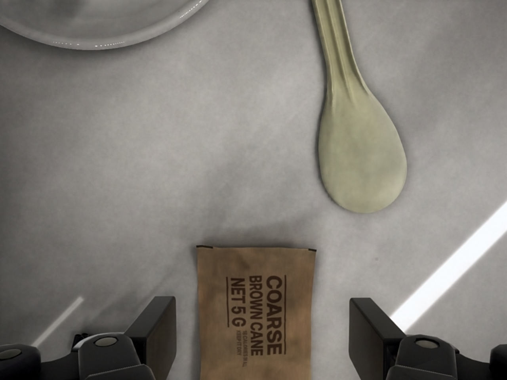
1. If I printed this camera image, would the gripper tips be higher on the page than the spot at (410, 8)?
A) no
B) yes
A)
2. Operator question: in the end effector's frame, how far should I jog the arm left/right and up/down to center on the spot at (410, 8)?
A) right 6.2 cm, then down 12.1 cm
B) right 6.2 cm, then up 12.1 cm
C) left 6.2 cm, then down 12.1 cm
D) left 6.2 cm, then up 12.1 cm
B)
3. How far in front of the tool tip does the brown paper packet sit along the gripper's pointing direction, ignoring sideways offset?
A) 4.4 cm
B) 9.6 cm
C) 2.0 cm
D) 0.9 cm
C)
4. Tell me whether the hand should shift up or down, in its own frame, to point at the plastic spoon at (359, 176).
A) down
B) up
B)
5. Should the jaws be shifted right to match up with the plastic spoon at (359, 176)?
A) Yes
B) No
A)
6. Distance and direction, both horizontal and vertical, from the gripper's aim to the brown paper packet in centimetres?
right 0.6 cm, then down 1.1 cm
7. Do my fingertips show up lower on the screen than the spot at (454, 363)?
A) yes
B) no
B)
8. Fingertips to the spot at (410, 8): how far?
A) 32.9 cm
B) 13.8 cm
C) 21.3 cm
B)
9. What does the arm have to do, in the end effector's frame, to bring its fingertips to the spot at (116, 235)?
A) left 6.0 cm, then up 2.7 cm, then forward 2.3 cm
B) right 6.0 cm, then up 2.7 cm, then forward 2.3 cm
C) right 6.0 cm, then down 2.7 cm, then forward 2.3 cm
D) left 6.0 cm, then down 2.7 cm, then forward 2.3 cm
A)
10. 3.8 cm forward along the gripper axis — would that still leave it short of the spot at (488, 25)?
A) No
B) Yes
A)
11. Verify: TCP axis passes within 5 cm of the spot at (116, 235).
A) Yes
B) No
B)
